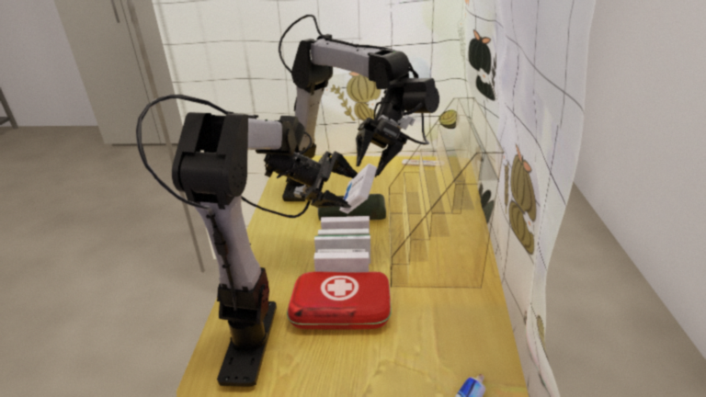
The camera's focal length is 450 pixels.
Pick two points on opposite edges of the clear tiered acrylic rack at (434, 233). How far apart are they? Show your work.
Physical size ≈ 45.8 cm
Opposite edges: (426, 287), (458, 97)
Apparent size = √((458 - 426)² + (287 - 97)²) = 193 px
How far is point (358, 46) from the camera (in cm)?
101.9
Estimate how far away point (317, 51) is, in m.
1.069
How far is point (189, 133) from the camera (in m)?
0.666
